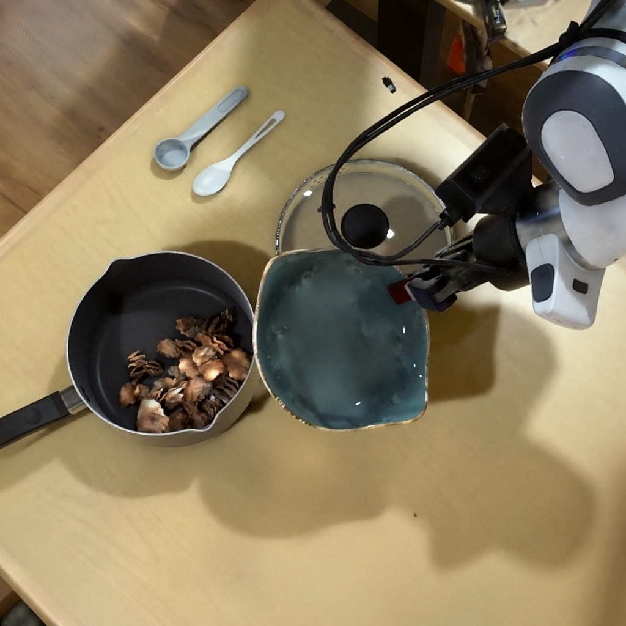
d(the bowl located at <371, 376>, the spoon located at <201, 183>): 0.355 m
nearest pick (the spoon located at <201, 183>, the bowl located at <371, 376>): the bowl
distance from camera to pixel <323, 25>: 1.313 m
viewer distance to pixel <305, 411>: 1.021 m
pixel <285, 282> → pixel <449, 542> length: 0.346 m
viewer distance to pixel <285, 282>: 1.012 m
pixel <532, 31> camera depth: 1.244 m
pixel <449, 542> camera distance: 1.121 m
